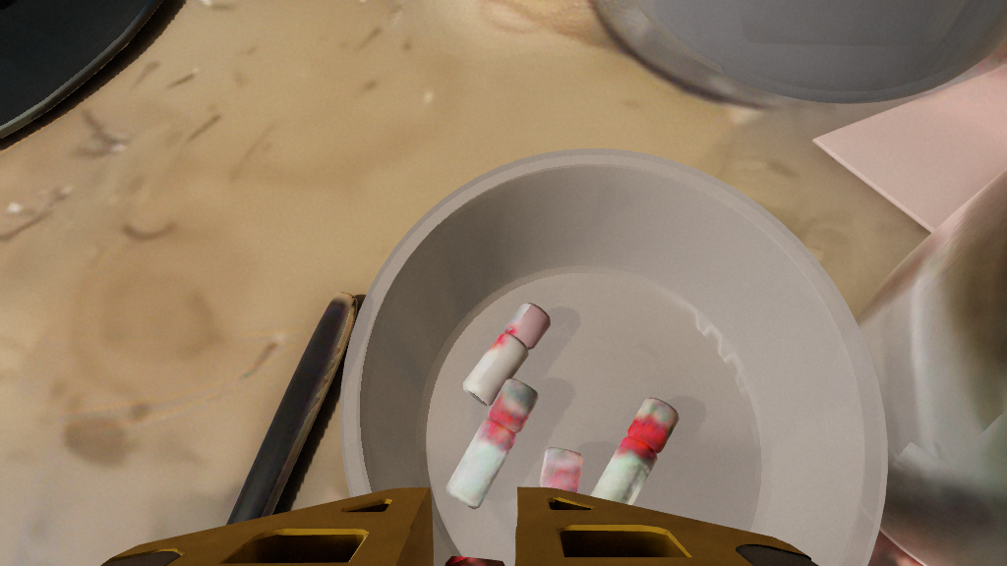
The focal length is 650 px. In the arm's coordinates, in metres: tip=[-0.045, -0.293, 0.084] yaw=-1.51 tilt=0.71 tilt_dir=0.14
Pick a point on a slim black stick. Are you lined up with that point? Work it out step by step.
Slim black stick: at (336, 323)
Going straight down, the gripper lands at: (504, 535)
Error right in the picture ≈ -0.041 m
Error up in the picture ≈ 0.049 m
Picture right, in the arm's axes = (cos(yaw), sin(yaw)) = (cos(-1.51), sin(-1.51)) = (0.061, -0.998)
Picture up, in the arm's axes = (-sin(yaw), cos(yaw)) = (0.998, 0.061)
Move = error right × picture right + error up × picture up = -0.041 × (0.061, -0.998) + 0.049 × (0.998, 0.061) = (0.046, 0.044) m
Goal = tip + move = (-0.045, -0.293) + (0.046, 0.044) = (0.001, -0.249) m
Length of the move = √(0.046² + 0.044²) = 0.064 m
Lined up (within 0.02 m)? 0.064 ≥ 0.02, so no
